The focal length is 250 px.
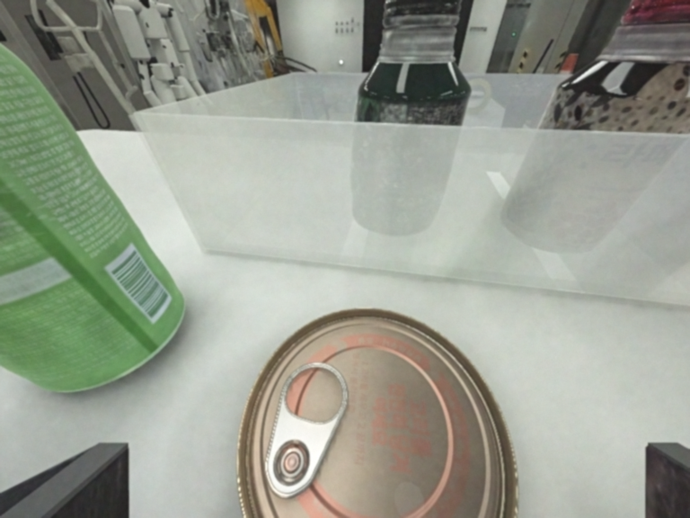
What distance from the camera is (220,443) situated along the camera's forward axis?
0.305ft

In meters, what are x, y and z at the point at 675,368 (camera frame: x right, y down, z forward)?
(0.152, 0.050, 0.113)

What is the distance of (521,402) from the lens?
0.10m

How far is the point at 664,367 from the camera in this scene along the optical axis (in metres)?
0.11

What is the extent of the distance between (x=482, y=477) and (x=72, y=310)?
13.5cm

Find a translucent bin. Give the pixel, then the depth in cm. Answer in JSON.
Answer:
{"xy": [506, 178], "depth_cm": 10.8}

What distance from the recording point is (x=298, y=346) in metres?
0.09

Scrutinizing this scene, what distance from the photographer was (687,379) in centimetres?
11.0

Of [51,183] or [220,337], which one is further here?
[220,337]

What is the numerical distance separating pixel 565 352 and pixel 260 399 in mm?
140

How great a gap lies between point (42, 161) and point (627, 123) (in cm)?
22.6

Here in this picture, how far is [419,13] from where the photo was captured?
11.2 centimetres

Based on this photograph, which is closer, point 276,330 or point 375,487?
point 375,487

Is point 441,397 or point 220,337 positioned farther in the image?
point 220,337

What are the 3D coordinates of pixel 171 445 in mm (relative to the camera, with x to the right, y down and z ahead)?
(-65, 70, 93)

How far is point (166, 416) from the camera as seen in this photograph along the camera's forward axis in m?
0.10

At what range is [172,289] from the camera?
123mm
